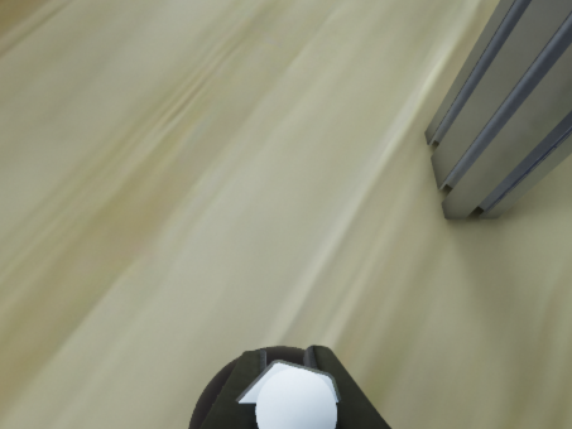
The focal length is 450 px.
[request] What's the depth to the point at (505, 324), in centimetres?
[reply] 21.6 cm.
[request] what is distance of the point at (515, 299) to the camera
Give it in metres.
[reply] 0.222 m.
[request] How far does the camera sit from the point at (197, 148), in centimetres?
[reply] 24.9 cm.
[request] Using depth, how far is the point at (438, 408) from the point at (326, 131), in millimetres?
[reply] 152 mm.
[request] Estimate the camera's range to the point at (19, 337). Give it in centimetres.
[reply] 19.8 cm.
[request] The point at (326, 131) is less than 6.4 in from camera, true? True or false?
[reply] False.
